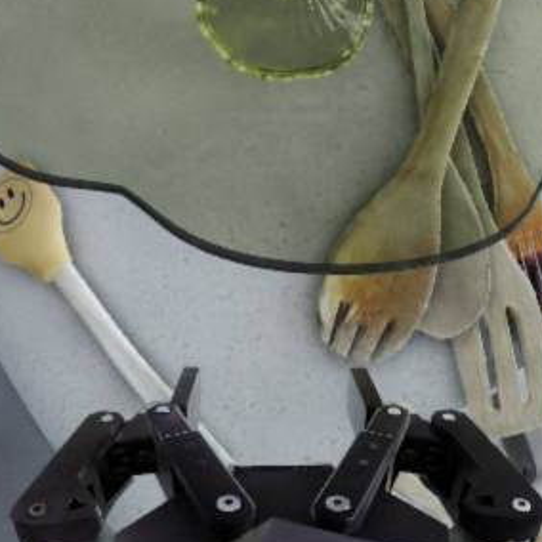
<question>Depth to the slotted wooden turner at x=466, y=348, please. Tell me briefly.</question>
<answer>252 mm or so.</answer>
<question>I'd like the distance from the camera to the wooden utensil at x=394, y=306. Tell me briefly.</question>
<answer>Approximately 246 mm.</answer>
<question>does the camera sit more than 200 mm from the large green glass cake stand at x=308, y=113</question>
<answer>no</answer>
